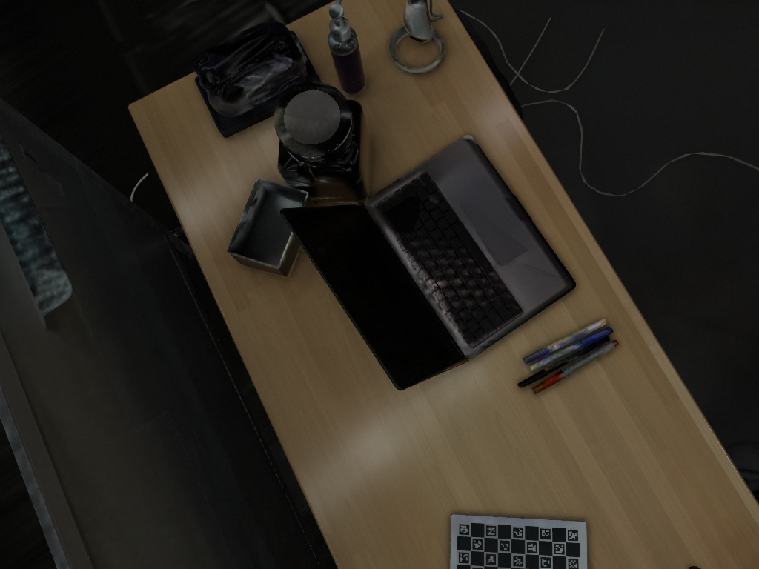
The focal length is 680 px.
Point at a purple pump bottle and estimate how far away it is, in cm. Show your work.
Location: (343, 36)
Edge pixels: (330, 51), (358, 44)
Size in pixels = √((358 - 330)² + (51 - 44)²) = 29 px
True size ≈ 4.6 cm
Depth = focal length · true size / size in pixels = 680 · 4.6 / 29 = 107.9 cm
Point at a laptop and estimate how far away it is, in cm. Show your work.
Location: (404, 268)
Edge pixels: (386, 186), (492, 344)
Size in pixels = √((492 - 386)² + (344 - 186)²) = 190 px
True size ≈ 31.4 cm
Depth = focal length · true size / size in pixels = 680 · 31.4 / 190 = 112.4 cm
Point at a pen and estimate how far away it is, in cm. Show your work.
Location: (535, 357)
Edge pixels: (523, 362), (606, 320)
Size in pixels = √((606 - 523)² + (362 - 320)²) = 93 px
True size ≈ 14.5 cm
Depth = focal length · true size / size in pixels = 680 · 14.5 / 93 = 106.0 cm
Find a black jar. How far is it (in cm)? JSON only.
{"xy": [327, 132], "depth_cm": 97.6}
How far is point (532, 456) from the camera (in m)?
1.033
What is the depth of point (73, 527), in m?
0.698
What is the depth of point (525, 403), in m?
1.051
